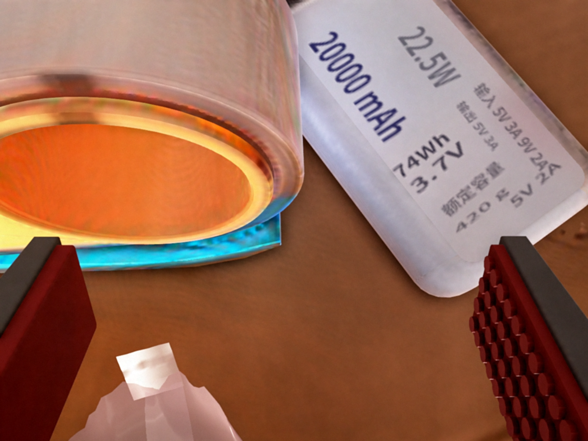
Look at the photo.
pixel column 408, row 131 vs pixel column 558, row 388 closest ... Pixel column 558, row 388.
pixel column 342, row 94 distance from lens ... 180 millimetres.
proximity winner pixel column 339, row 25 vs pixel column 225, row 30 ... Pixel column 225, row 30.
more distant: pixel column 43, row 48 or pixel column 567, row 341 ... Pixel column 43, row 48.
